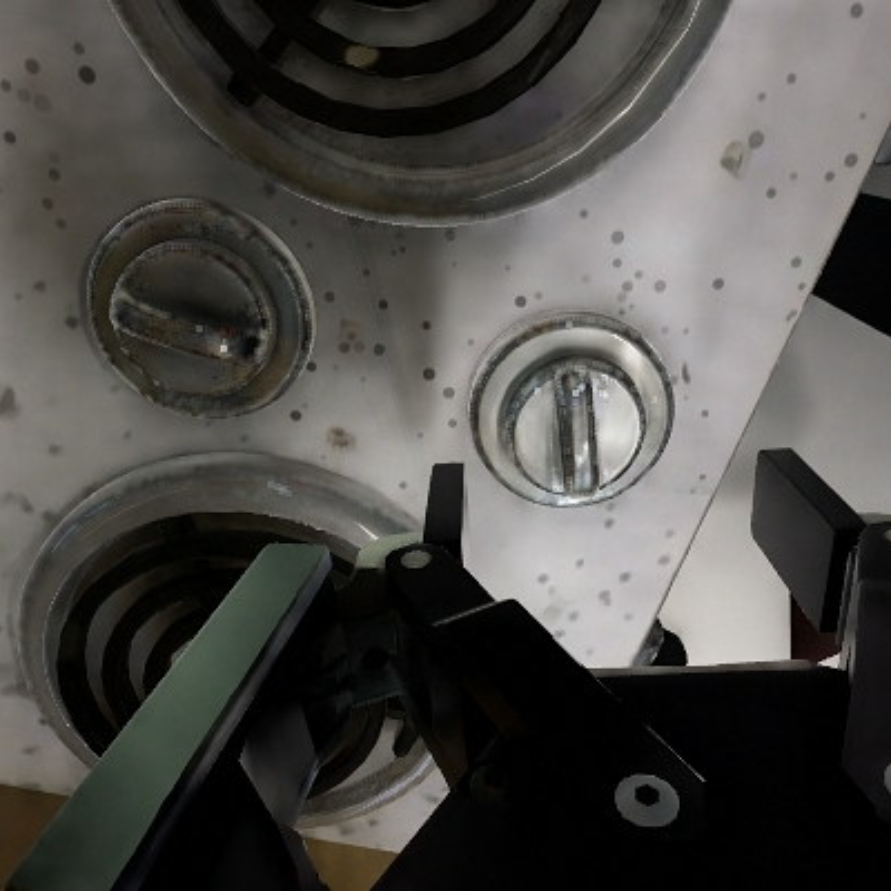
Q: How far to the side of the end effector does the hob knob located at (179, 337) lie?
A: Roughly 9.5cm to the left.
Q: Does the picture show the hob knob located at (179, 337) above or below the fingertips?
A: In the picture, the hob knob located at (179, 337) is above the fingertips.
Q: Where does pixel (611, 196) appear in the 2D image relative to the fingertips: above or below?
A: In the 2D image, pixel (611, 196) is above the fingertips.
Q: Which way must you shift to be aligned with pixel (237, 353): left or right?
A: Should be left.
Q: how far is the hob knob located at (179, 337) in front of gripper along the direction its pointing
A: Close to 1.1cm.
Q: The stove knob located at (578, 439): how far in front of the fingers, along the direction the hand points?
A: Something like 1.2cm.
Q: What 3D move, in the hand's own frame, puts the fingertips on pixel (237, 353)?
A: Go 8.3cm to the left, 2.5cm up and 1.4cm forward.
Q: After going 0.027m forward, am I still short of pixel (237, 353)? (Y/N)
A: N
